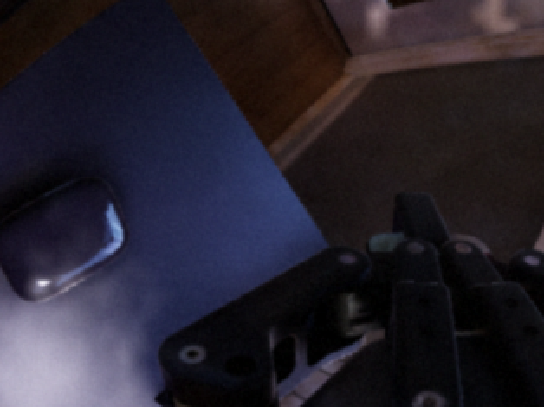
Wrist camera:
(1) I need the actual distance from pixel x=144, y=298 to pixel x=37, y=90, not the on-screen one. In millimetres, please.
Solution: 171
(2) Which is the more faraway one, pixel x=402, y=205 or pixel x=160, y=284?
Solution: pixel x=160, y=284
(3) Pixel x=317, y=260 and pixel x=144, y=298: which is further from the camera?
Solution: pixel x=144, y=298
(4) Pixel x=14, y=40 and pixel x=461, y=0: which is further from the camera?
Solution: pixel x=461, y=0
